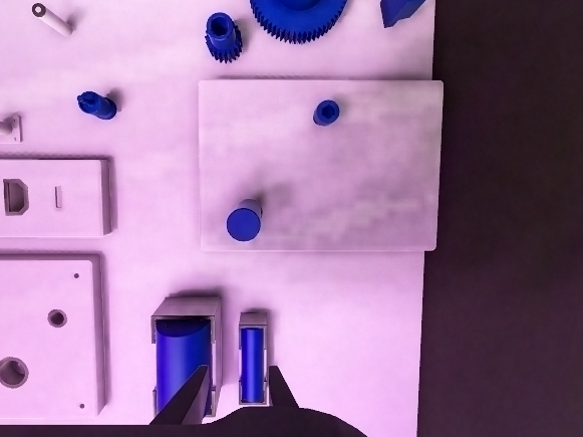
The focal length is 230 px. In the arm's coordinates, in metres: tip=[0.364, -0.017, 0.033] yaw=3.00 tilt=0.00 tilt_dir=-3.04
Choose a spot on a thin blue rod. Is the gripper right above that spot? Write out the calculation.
Thin blue rod: pixel (250, 352)
Where the gripper would land: (247, 307)
Error right in the picture ≈ 0.003 m
Error up in the picture ≈ -0.021 m
Picture right, in the arm's axes = (cos(yaw), sin(yaw)) = (cos(3.00), sin(3.00)) = (-0.990, 0.141)
Picture up, in the arm's axes = (-sin(yaw), cos(yaw)) = (-0.141, -0.990)
Move = error right * picture right + error up * picture up = 0.003 * (-0.990, 0.141) + (-0.021) * (-0.141, -0.990) = (0.000, 0.021) m
New position = tip + move = (0.364, -0.017) + (0.000, 0.021) = (0.364, 0.004) m
Distance to move = sqrt(0.000^2 + 0.021^2) = 0.021 m
Lined up (within 0.02 m)? 0.021 >= 0.02, so no
